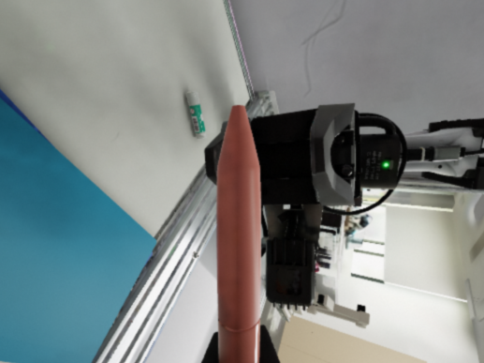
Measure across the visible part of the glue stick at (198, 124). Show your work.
Real span ≈ 5.8 cm
Edges: (194, 105), (201, 138)
Span in pixels = √((201 − 194)² + (138 − 105)²) = 34 px
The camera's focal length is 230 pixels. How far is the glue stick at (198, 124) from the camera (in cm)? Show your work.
Distance = focal length × real span ÷ span in pixels = 230 × 5.8 ÷ 34 = 39.2 cm
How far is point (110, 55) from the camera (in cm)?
28.2
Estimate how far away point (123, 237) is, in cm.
30.1
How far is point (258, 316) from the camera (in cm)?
6.2
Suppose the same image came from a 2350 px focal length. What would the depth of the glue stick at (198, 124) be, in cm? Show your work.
Distance = focal length × real span ÷ span in pixels = 2350 × 5.8 ÷ 34 = 400.9 cm
